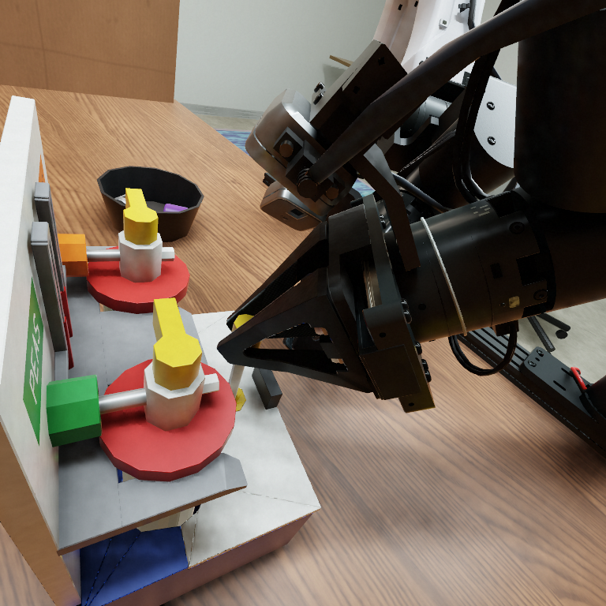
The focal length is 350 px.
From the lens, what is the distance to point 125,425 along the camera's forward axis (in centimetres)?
13.3

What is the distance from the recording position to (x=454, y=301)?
144mm

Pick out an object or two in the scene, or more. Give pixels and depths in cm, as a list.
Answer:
- stopper (170, 394): 12.3 cm

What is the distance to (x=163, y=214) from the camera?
423 millimetres

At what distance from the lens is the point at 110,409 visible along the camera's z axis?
0.406 ft

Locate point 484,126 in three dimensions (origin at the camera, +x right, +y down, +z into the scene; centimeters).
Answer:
(11.6, -11.2, 22.5)

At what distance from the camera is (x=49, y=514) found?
0.097 m

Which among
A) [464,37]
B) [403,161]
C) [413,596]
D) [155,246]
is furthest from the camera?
[403,161]

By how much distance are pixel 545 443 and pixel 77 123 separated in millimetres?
881

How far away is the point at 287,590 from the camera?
22.8cm

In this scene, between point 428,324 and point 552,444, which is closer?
point 428,324

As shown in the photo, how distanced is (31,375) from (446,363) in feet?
1.447

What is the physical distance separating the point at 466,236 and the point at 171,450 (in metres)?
0.142

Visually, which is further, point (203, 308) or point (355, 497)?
point (203, 308)

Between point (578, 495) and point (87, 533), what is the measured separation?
43.8 cm

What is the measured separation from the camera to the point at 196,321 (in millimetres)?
290

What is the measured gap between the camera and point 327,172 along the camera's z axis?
0.338ft

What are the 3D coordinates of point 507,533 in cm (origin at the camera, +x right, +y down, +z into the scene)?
(17.5, 19.7, 30.2)
